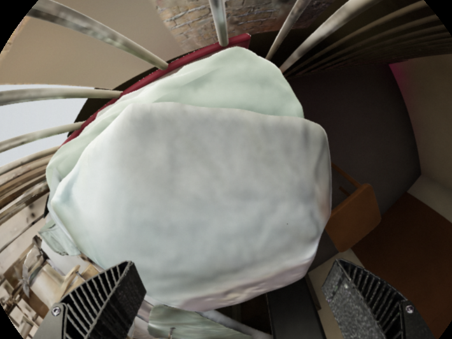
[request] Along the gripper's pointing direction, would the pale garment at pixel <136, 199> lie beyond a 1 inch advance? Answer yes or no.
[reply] yes
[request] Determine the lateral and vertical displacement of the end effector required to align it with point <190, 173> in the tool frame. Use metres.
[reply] left: 0.04 metres, then up: 0.03 metres
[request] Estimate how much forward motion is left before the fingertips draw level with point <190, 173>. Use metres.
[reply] roughly 0.07 metres
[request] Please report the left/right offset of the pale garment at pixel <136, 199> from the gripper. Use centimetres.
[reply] left: 10 centimetres
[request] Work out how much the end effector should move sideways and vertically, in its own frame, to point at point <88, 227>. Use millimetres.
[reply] left: 203 millimetres, then down: 44 millimetres
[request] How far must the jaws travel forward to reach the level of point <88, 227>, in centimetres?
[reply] roughly 8 centimetres
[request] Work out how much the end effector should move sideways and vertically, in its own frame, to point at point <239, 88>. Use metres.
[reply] right: 0.01 metres, then up: 0.11 metres
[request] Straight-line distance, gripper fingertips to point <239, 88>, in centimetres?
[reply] roughly 14 centimetres
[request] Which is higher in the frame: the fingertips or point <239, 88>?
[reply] point <239, 88>
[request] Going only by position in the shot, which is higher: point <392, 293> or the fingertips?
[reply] the fingertips
